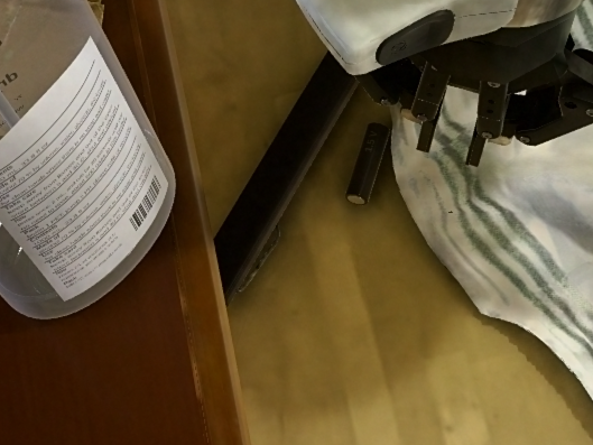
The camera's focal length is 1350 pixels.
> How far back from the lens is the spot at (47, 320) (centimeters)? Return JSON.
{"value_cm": 61.9}
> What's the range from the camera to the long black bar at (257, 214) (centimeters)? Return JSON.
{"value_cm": 78.0}
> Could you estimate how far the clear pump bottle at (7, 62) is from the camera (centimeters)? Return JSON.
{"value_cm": 46.8}
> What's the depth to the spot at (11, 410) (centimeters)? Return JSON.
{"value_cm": 60.1}
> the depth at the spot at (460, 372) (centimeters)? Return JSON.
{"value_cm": 74.0}
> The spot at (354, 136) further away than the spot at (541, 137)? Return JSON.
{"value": true}
